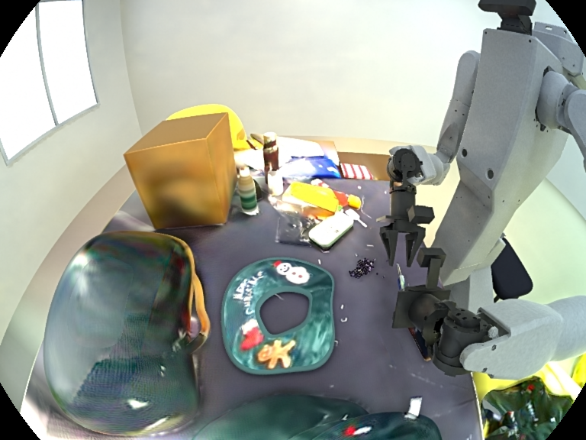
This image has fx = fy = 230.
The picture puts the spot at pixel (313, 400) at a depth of thirty-five centimetres.
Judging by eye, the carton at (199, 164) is sixty centimetres from the camera.
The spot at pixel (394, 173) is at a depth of forty-six centimetres.
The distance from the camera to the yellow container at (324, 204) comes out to seventy-seven centimetres.
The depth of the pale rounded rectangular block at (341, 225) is seventy-one centimetres.
